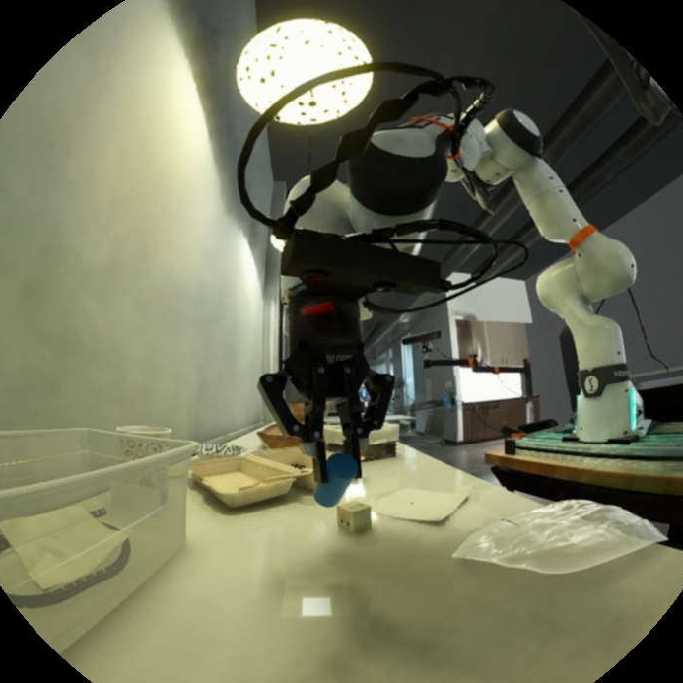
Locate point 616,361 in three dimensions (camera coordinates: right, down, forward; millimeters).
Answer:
(514, 30, 357)

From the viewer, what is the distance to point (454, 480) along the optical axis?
45.6 cm

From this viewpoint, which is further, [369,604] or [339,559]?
[339,559]

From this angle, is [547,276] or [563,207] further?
[547,276]

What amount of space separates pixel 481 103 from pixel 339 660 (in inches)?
16.98

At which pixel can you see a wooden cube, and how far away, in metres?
[353, 522], 0.282 metres

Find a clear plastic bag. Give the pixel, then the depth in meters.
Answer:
(552,546), 0.128 meters

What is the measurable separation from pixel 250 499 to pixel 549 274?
71.3cm

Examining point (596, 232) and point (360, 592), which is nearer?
point (360, 592)

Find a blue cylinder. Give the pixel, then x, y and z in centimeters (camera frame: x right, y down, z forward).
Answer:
(339, 481), at (-0.2, 11.9, 22.3)

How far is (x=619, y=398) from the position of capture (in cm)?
33.9

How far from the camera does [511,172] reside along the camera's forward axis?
17.71 inches

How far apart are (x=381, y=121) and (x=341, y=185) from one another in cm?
22.1

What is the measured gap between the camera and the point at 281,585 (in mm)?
173

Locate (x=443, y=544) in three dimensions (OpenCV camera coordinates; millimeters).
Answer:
(107, 211, 233)

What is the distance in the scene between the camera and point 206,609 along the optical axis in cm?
12.5

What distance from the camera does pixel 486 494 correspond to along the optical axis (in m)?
0.359

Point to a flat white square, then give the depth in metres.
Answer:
[393, 505], 0.366 metres

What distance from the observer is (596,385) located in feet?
1.238

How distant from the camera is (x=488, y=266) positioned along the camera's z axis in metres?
0.272

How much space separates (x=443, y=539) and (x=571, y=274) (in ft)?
1.772
